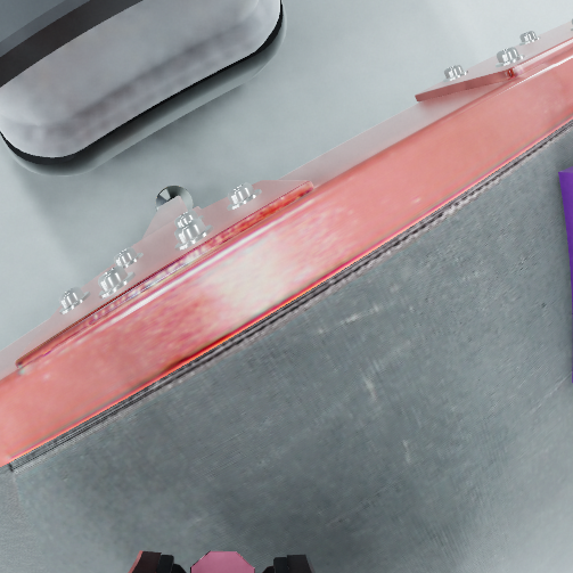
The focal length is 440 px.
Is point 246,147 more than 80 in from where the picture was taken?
no

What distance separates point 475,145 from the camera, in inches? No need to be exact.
7 in

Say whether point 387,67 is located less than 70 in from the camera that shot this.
yes

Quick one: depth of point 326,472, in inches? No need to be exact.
8 in

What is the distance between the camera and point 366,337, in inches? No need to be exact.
7 in

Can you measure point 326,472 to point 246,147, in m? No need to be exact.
0.82 m

